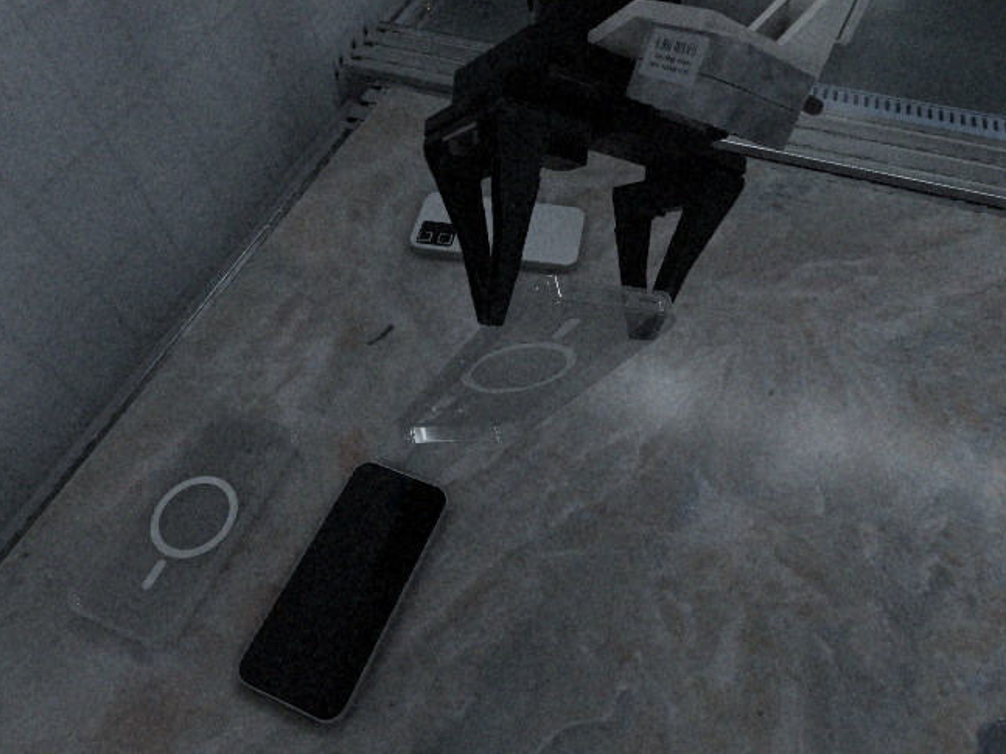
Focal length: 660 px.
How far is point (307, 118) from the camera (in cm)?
72.4
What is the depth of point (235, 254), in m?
0.59
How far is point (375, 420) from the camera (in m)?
0.48
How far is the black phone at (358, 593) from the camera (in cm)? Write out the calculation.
Real span ≈ 7.1 cm
Edges: (297, 563), (396, 613)
Apparent span = √((396 - 297)² + (613 - 563)²) = 111 px
Depth = focal length · real span / apparent span = 660 · 7.1 / 111 = 42.2 cm
